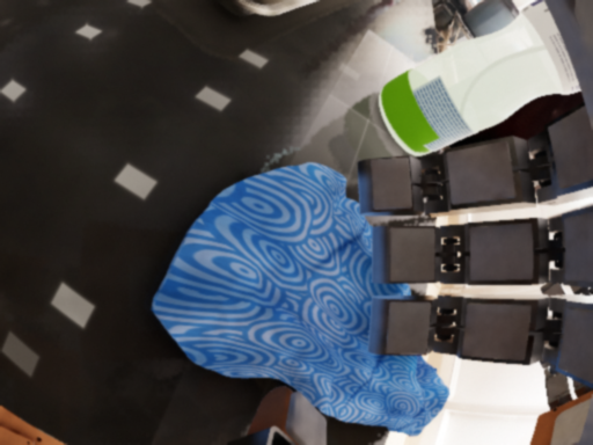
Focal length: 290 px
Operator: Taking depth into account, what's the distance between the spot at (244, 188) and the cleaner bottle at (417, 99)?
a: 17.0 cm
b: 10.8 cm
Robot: a: 17.0 cm
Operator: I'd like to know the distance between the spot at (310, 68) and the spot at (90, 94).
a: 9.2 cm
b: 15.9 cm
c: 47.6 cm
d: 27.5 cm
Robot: b: 15.9 cm
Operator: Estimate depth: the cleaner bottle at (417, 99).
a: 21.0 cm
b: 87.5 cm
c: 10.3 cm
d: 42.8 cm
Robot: a: 21.0 cm
